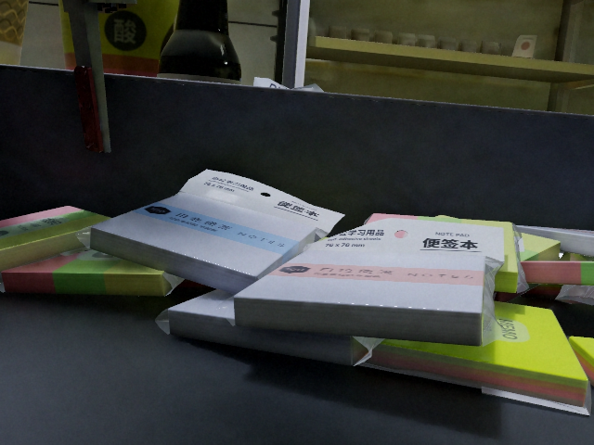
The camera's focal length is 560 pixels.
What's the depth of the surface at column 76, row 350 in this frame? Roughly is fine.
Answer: around 8 inches
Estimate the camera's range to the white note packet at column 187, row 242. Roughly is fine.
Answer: around 9 inches
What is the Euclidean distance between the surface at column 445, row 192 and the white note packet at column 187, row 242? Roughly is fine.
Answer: around 8 inches
